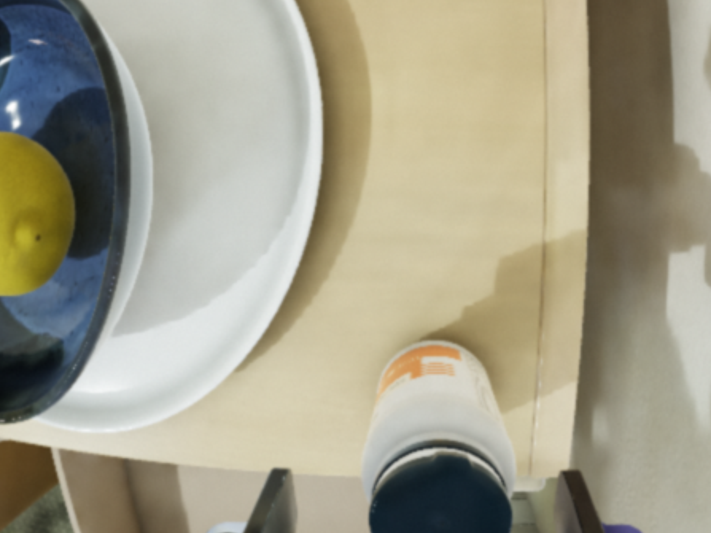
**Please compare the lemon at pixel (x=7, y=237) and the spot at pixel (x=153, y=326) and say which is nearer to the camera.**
the lemon at pixel (x=7, y=237)

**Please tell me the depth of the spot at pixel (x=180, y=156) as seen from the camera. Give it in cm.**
about 22.7 centimeters

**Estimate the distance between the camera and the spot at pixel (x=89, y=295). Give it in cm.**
about 22.1 centimeters

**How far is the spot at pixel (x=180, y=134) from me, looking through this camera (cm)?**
about 22.5 centimeters

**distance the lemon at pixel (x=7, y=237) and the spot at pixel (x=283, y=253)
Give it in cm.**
about 11.2 centimeters

